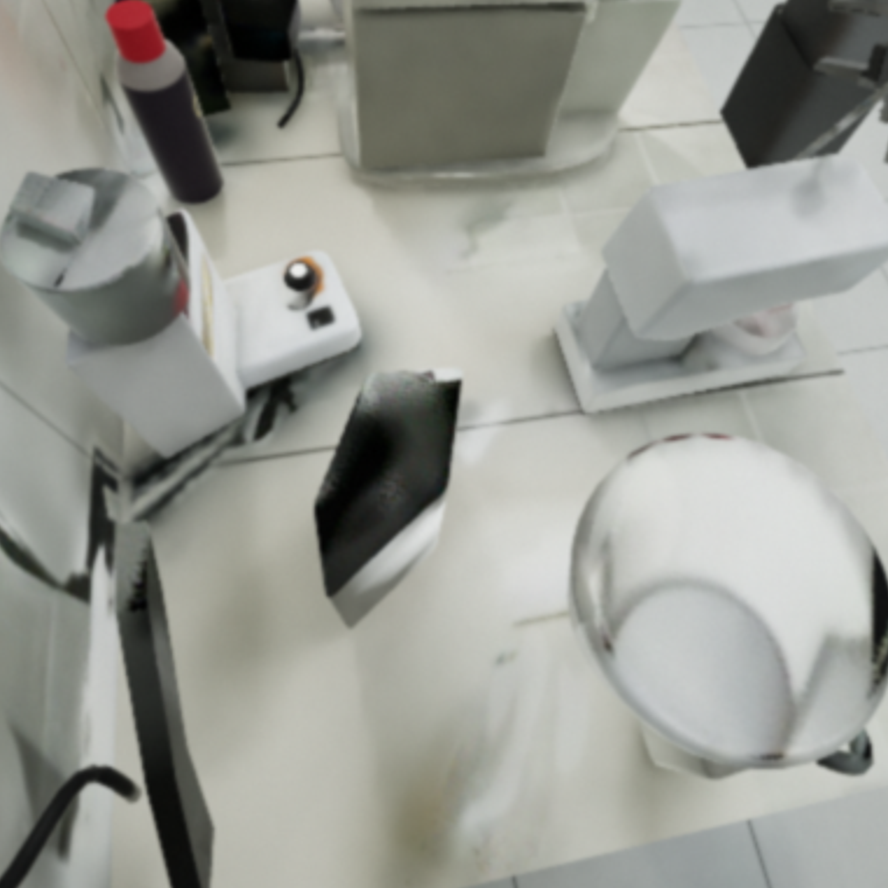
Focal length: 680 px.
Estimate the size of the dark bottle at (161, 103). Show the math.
True span ≈ 17.7 cm
Opposite edges: (126, 0), (196, 204)
Span in the image = √((196 - 126)² + (204 - 0)²) = 216 px
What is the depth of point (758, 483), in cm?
33.8
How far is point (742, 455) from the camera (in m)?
0.34
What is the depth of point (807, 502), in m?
0.34
